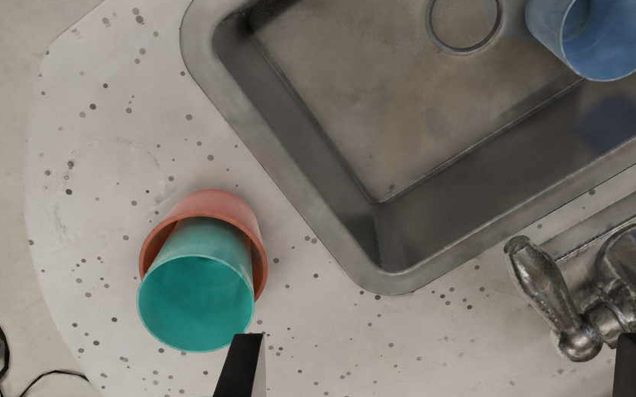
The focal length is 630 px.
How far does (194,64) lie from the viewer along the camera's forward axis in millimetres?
287

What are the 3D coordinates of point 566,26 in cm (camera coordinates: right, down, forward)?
(13.8, -9.6, 35.1)

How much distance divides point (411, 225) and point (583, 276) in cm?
9.4

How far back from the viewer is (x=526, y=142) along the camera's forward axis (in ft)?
1.166

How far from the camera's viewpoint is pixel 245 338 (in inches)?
5.70

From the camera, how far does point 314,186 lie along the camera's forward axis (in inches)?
12.38

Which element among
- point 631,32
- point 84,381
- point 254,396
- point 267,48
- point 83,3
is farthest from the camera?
point 84,381

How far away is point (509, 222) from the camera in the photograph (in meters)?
0.326

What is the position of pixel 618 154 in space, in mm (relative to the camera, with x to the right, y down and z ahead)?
(148, -22, 313)

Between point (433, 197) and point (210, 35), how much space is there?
0.531ft

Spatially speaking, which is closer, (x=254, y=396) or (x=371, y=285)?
(x=254, y=396)

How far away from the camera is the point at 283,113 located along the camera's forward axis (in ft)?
1.078

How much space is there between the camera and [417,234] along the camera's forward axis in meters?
0.353

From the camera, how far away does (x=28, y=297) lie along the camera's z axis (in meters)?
0.987

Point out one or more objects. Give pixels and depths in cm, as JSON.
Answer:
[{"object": "tap lever", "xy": [575, 342], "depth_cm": 29.7}, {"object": "blue cup", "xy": [621, 13], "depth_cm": 32.0}]

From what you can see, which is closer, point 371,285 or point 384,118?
point 371,285

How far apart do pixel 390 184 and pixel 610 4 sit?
0.504 feet

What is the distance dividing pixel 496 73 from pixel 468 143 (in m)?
0.044
